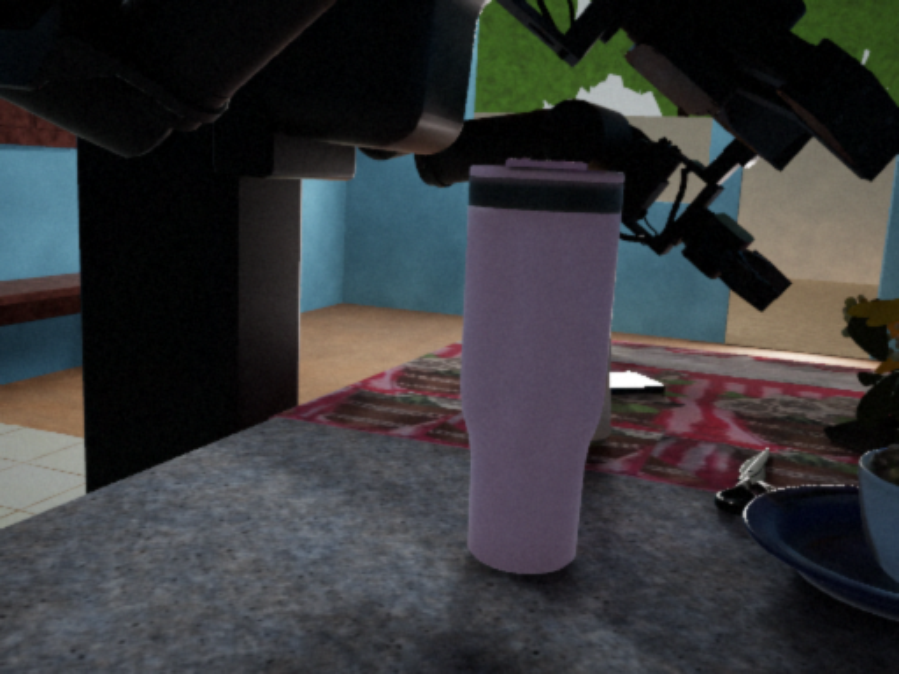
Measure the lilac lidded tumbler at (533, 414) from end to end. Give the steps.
Real size ≈ 23.0 cm
Edges: (525, 573), (546, 179)
Apparent size = √((546 - 525)² + (573 - 179)²) = 395 px
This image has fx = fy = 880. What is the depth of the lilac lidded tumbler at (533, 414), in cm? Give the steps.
Distance from the camera = focal length · real size / apparent size = 880 · 23.0 / 395 = 51.2 cm
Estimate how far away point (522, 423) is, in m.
0.500
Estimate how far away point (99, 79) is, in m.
0.530
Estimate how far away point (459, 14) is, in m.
0.794
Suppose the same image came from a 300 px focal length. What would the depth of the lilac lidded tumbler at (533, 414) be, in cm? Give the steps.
Distance from the camera = focal length · real size / apparent size = 300 · 23.0 / 395 = 17.5 cm
